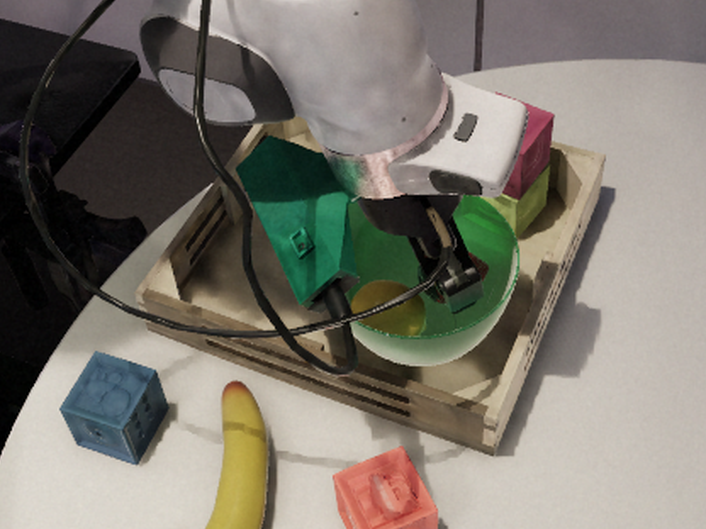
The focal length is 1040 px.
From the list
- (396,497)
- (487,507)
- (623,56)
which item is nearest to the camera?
(396,497)

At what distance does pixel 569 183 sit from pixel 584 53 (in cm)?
84.1

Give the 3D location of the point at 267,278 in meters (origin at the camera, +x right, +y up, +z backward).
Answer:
(-0.073, -0.012, -0.886)

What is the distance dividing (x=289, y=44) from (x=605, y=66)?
21.96 inches

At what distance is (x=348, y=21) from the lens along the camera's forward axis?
544mm

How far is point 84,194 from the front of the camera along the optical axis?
6.563 ft

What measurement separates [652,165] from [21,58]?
0.63 meters

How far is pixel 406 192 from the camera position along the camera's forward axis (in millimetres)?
654

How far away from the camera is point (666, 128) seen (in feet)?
3.20

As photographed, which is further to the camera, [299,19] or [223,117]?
[223,117]

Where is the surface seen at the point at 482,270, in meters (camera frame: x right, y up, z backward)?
(0.101, -0.005, -0.820)

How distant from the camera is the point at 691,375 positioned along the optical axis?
808 millimetres

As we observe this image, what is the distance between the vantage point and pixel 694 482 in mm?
753

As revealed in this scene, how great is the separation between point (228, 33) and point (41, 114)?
468 mm

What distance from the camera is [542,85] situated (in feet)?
3.36

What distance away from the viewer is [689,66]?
3.370 ft

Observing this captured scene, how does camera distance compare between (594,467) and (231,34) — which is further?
(594,467)
